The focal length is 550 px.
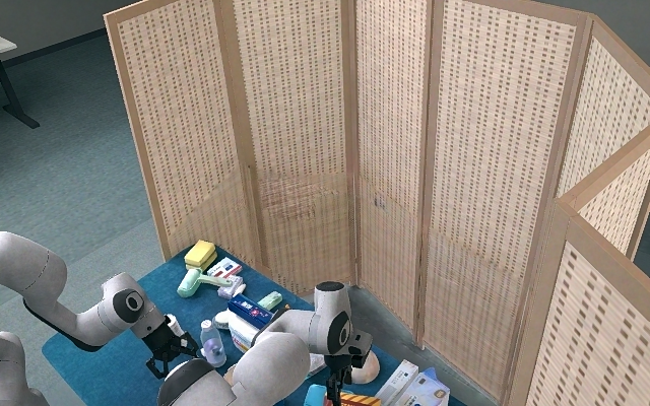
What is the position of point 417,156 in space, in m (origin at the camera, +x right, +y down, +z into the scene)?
(0.350, -0.174, 2.053)

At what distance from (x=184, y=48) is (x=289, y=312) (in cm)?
105.2

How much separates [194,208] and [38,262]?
1013mm

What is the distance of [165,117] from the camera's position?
1891mm

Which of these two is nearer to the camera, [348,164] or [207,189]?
[207,189]

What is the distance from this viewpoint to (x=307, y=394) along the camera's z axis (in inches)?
60.13

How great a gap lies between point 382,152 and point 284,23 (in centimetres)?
65.0

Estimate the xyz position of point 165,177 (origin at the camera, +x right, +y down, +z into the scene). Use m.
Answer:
(-0.583, -0.094, 1.987)

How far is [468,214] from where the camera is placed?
196.1 cm

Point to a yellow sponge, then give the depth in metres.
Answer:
(202, 254), 2.023 metres

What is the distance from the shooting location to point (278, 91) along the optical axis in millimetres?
2193

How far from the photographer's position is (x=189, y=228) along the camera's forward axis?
7.174 feet

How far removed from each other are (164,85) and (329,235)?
1.206m

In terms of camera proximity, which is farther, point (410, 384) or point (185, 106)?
point (185, 106)

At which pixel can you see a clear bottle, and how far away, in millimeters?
(210,341), 1616 millimeters

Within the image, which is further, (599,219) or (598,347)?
(599,219)

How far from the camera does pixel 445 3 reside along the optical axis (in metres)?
1.629

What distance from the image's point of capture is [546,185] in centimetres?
163.1

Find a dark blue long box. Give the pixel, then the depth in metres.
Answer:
[252, 310], 1.660 metres

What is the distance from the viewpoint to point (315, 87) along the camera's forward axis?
2.245 metres
